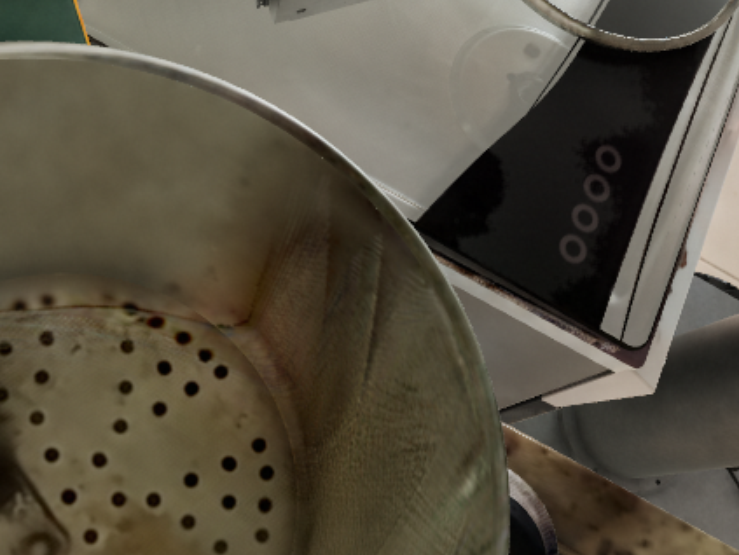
The stove at [512, 339] sits 20.5in from the camera.
Pixel [261, 520] and pixel [67, 81] differ in depth, and the closer of them is pixel [67, 81].
The depth of pixel [441, 283] is 7.2in.
The image puts pixel [250, 308] at a depth of 9.5in.
